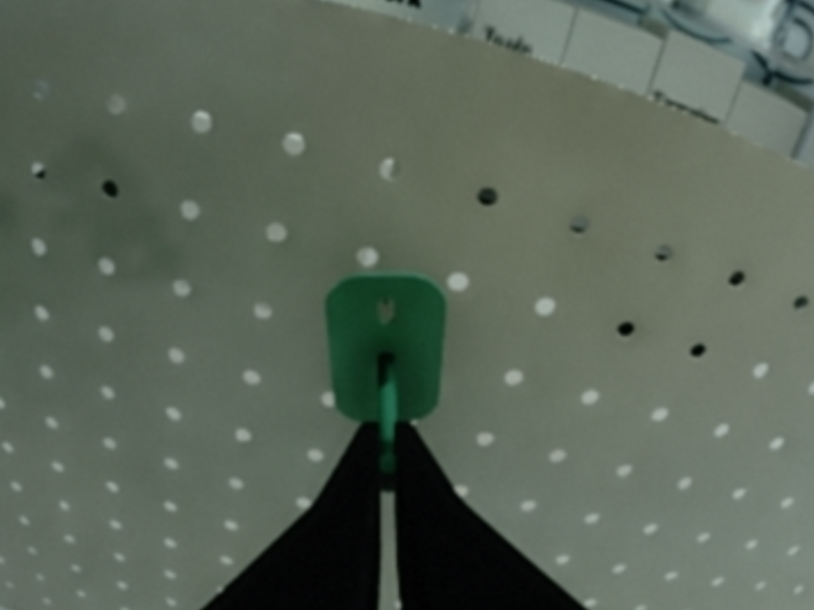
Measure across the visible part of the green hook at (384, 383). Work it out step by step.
Real span ~ 2.4 cm
Edge pixels: (331, 383), (440, 383)
Span in pixels = 440 - 331 = 109 px
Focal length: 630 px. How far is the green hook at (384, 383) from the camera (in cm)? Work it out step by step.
Depth = focal length * real span / span in pixels = 630 * 2.4 / 109 = 13.9 cm
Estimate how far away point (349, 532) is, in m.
0.07
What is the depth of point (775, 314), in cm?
16.9
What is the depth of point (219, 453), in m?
0.22
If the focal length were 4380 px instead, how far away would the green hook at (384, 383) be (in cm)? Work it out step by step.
Depth = focal length * real span / span in pixels = 4380 * 2.4 / 109 = 96.4 cm
